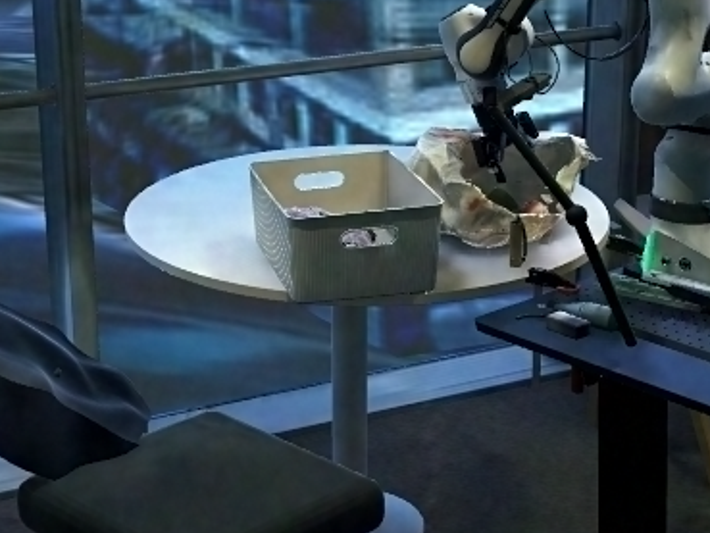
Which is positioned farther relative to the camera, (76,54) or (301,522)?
(76,54)

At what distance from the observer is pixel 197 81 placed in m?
3.982

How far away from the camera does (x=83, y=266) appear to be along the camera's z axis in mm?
3963

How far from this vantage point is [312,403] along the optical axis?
14.608ft

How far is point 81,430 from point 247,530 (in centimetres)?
33.3

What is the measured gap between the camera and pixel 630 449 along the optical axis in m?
3.239

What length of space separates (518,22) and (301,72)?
1.042 meters

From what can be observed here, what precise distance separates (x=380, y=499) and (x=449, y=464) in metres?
1.627

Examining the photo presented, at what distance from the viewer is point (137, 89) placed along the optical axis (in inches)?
154.29

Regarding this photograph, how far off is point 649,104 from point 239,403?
183.2 cm

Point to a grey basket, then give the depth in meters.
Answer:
[318, 245], 3.055 meters

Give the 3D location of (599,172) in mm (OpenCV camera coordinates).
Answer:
(664, -256, 4691)

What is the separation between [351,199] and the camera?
3.441 meters

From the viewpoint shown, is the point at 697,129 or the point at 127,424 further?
the point at 697,129

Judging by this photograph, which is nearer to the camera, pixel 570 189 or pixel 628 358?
pixel 628 358

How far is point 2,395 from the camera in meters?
2.470

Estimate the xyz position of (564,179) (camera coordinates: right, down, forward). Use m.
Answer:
(0.413, -0.171, 3.406)

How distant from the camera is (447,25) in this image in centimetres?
331.2
